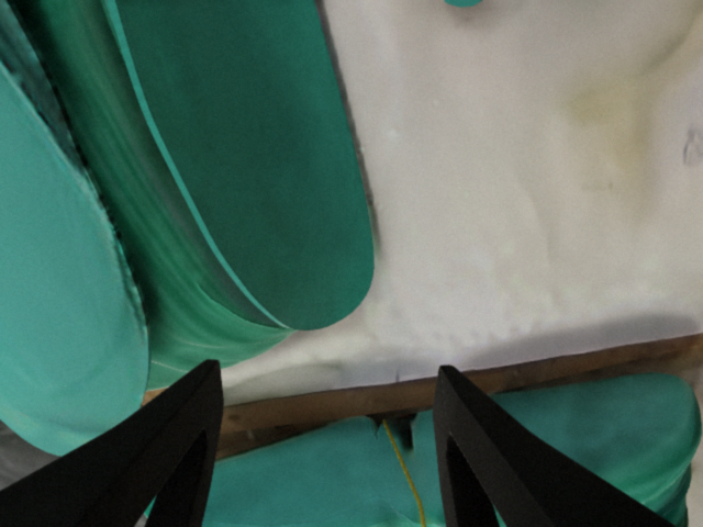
Looking at this photo, what's the depth of the brown cardboard sheet @ (387, 395)?
A. 9.4 in
B. 19.7 in
Answer: A
What is the distance between the camera and the point at (417, 209)?
A. 13.9 in
B. 7.5 in
Answer: B
What's the z-distance of the point at (535, 275) from the camera?
A. 13.7 in
B. 23.5 in
C. 8.0 in
Answer: C
Is the point at (687, 104) farther from the camera than the point at (232, 182)?
A. No
B. Yes
Answer: B
Camera distance of the point at (286, 216)?
A. 6.2 in
B. 10.0 in
Answer: A
Where along the depth axis is the point at (590, 221), counting from the camera?
A. 2.4 in
B. 5.1 in
C. 7.5 in
D. 3.5 in
Answer: C
Compute the depth of the point at (470, 188) in camera coordinates.
A. 7.3 in
B. 13.8 in
Answer: A
